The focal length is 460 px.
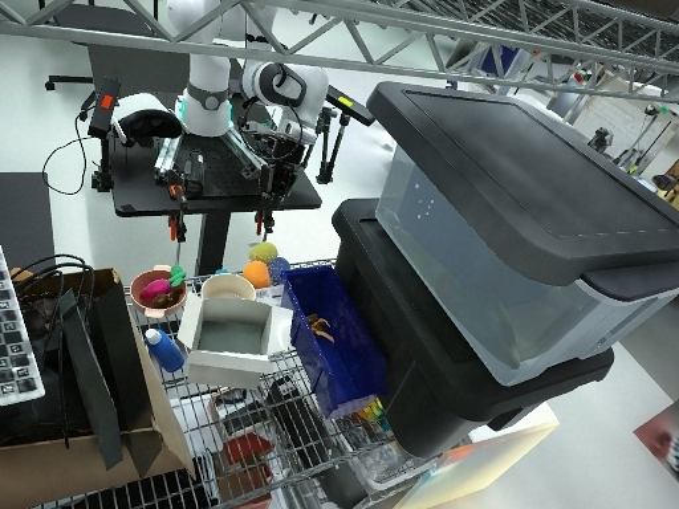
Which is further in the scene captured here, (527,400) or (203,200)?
(203,200)

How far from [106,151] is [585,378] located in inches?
44.35

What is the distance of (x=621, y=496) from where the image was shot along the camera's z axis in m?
1.938

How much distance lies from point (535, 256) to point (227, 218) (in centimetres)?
107.6

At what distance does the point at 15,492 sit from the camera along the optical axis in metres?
0.668

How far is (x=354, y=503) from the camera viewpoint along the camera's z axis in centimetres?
133.6

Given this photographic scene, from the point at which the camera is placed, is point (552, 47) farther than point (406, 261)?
No

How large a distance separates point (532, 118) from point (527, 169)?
0.279 meters

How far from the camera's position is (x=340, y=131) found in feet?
4.392

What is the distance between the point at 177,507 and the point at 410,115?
84.3 cm

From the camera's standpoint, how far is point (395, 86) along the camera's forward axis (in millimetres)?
894

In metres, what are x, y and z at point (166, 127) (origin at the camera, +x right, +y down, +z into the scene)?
(-0.493, -0.361, 1.323)

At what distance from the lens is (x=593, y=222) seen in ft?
2.233

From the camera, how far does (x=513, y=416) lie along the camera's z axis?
1.016 m

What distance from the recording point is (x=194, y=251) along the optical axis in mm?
2233

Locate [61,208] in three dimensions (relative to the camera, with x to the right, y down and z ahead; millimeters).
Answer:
(-1305, -215, 2181)

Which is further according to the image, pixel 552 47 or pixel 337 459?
pixel 337 459
